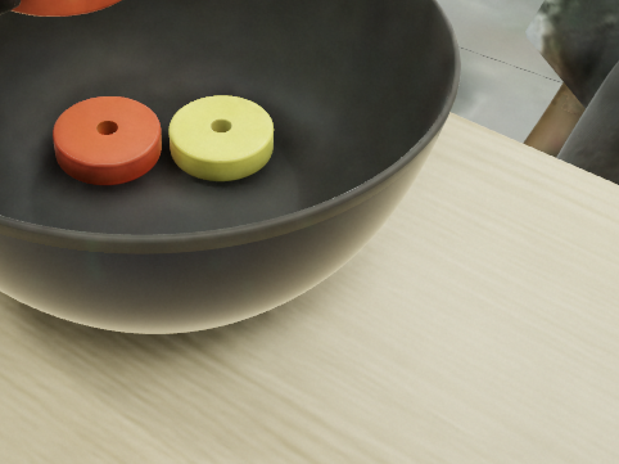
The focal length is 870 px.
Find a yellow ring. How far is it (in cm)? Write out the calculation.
Pixel: (227, 143)
Endpoints: (169, 138), (273, 138)
Size in the image = 273 - 169 = 104 px
Physical size ≈ 3.5 cm
Depth = focal length × physical size / size in the image = 870 × 3.5 / 104 = 29.3 cm
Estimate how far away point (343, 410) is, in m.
0.231
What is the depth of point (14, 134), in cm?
30.0
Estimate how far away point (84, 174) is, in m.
0.285
